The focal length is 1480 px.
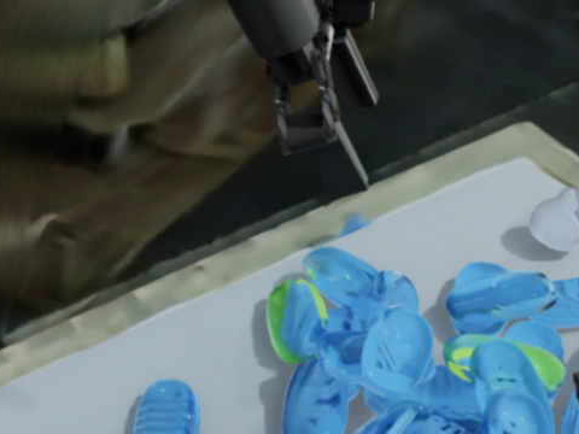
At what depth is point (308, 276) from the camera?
4.792 ft

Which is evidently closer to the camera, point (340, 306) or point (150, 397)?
point (150, 397)

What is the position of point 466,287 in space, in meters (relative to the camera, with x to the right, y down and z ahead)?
(0.172, 0.069, 1.444)

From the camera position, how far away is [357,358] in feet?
4.486

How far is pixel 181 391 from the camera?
53.11 inches

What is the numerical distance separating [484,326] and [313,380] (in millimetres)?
210

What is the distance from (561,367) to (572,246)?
8.09 inches

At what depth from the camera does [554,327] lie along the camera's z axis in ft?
4.760

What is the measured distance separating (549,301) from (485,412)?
24.3 centimetres

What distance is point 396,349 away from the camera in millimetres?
1362

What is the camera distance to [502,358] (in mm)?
1346

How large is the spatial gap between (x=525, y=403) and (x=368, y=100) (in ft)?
1.310

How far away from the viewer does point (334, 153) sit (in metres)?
0.901

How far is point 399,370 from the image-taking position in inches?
52.78

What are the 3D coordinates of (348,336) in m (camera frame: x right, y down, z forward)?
(0.054, 0.111, 1.367)

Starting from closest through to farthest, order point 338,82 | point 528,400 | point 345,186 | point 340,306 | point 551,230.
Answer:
point 345,186 → point 338,82 → point 528,400 → point 340,306 → point 551,230

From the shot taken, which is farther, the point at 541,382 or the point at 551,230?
the point at 551,230
